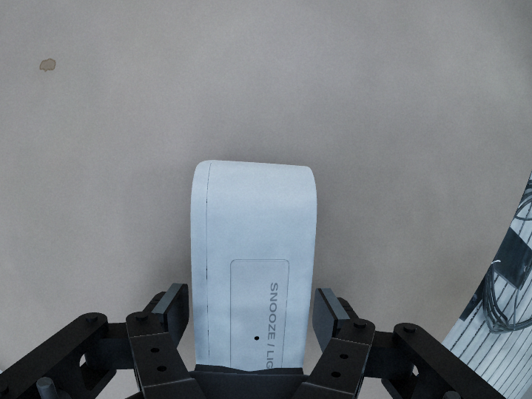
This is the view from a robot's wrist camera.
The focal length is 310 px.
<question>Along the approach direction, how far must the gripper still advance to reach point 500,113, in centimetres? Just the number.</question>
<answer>3.8</answer>
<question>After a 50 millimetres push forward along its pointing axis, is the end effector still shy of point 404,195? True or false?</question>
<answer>False.</answer>
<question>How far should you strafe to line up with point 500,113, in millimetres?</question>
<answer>right 186</answer>
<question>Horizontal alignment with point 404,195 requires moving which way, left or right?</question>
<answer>right</answer>
